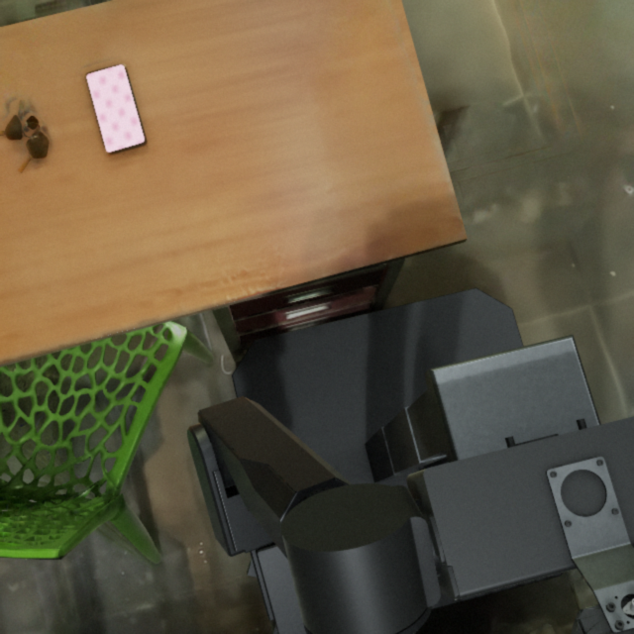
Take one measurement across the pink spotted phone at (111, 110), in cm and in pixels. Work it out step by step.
True size ≈ 6.9 cm
Edges: (95, 115), (136, 104)
Size in pixels = √((136 - 95)² + (115 - 104)²) = 42 px
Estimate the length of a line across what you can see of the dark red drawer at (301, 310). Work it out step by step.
True size ≈ 27.9 cm
Edges: (236, 327), (374, 292)
Size in pixels = √((374 - 236)² + (327 - 292)²) = 142 px
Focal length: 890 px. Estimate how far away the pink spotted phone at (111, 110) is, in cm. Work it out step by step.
Depth = focal length × true size / size in pixels = 890 × 6.9 / 42 = 146.2 cm
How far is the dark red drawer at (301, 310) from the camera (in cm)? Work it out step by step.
Depth = focal length × true size / size in pixels = 890 × 27.9 / 142 = 174.9 cm
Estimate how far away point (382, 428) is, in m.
1.458
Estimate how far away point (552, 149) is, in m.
2.227
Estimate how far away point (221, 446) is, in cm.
104.9
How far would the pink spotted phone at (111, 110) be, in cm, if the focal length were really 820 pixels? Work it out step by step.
Depth = focal length × true size / size in pixels = 820 × 6.9 / 42 = 134.7 cm
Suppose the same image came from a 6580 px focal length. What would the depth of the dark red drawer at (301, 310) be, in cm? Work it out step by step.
Depth = focal length × true size / size in pixels = 6580 × 27.9 / 142 = 1292.8 cm
